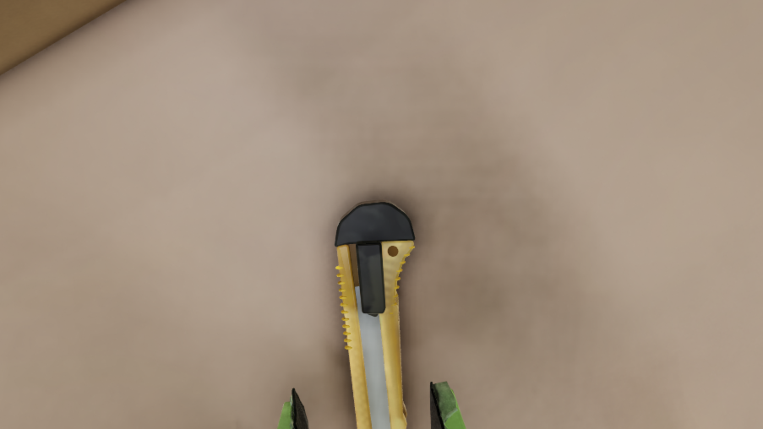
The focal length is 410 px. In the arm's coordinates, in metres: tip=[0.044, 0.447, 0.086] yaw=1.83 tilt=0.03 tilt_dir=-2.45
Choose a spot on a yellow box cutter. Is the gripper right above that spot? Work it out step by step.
Yellow box cutter: pixel (375, 323)
Going straight down, the gripper lands at: (367, 354)
Offset right in the image ≈ 0.005 m
Offset up in the image ≈ 0.015 m
Image right, in the arm's axes = (cos(yaw), sin(yaw)) = (cos(1.83), sin(1.83)) = (-0.256, 0.967)
Image up, in the arm's axes = (-sin(yaw), cos(yaw)) = (-0.967, -0.256)
Move = offset right * image right + offset up * image up = 0.005 * (-0.256, 0.967) + 0.015 * (-0.967, -0.256) = (-0.016, 0.001) m
Target = tip + move = (0.044, 0.447) + (-0.016, 0.001) = (0.028, 0.448) m
Distance to move = sqrt((-0.016)^2 + 0.001^2) = 0.016 m
Lined up (within 0.02 m)? 0.016 < 0.02, so yes
